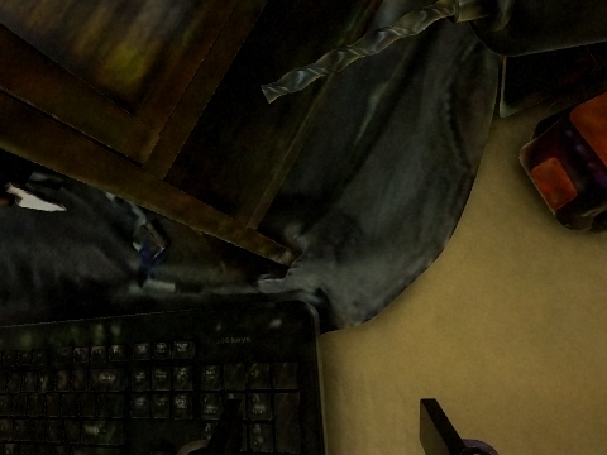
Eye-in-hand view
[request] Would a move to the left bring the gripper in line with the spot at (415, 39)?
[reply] no
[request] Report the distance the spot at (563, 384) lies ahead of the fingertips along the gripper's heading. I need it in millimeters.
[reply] 26 mm
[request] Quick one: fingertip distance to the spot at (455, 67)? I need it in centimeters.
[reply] 23.7 cm
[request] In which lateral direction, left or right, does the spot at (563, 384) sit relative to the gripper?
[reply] right
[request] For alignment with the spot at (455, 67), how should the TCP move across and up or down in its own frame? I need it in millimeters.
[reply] right by 95 mm; up by 201 mm
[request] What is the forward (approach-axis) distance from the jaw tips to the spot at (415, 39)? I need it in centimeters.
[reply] 13.1 cm
